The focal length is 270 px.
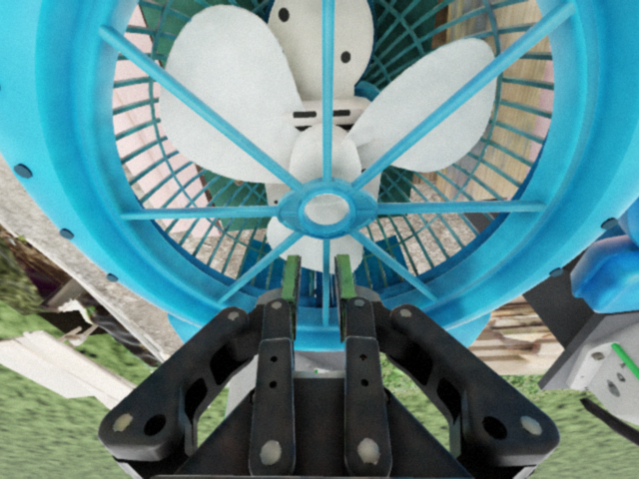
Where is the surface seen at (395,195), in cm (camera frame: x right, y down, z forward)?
(7.4, -4.4, 26.5)

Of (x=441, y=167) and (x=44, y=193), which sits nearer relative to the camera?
(x=44, y=193)

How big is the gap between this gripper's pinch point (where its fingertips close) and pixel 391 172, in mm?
137

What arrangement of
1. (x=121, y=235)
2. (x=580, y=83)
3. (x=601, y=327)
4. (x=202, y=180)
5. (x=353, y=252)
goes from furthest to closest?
1. (x=601, y=327)
2. (x=202, y=180)
3. (x=353, y=252)
4. (x=121, y=235)
5. (x=580, y=83)

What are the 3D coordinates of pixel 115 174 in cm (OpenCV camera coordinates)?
(-9.7, -3.1, 12.2)

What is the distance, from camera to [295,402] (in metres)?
0.085

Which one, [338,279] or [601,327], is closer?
[338,279]

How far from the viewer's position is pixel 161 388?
0.086 meters

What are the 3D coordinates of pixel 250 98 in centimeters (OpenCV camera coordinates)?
(-3.9, -7.9, 14.7)

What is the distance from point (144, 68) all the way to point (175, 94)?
11 millimetres

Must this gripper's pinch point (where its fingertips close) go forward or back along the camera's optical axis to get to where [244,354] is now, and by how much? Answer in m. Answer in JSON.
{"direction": "back", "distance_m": 0.045}

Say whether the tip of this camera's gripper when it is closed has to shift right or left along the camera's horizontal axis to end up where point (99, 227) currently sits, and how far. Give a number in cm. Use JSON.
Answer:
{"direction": "left", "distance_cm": 10.4}

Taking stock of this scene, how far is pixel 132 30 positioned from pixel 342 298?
16.1cm

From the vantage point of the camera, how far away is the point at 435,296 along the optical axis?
176mm

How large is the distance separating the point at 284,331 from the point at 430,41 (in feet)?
0.696

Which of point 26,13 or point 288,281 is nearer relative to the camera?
point 26,13

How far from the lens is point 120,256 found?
0.133 meters

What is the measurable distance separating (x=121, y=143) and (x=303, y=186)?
0.240m

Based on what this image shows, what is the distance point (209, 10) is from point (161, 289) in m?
0.145

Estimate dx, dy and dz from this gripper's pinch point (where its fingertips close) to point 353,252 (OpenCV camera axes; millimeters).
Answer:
(26, -9, 33)

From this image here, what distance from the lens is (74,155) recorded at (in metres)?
0.103

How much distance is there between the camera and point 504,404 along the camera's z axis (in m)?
0.082

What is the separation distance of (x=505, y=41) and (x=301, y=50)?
0.462ft

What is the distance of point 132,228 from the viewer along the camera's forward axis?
0.136 m

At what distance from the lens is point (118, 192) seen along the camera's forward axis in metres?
0.125

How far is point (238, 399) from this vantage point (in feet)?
1.232

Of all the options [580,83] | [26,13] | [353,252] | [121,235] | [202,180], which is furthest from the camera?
[202,180]
